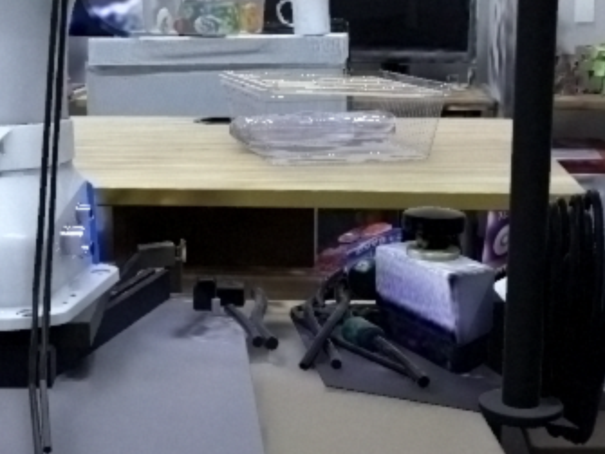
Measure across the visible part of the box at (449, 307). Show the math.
Real size: about 12.7 cm
Edge pixels: (399, 242), (487, 356)
Size in pixels = sqrt((487 - 399)^2 + (356 - 242)^2) = 144 px
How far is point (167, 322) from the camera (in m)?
1.019
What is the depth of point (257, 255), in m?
2.438
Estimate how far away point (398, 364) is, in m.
0.906
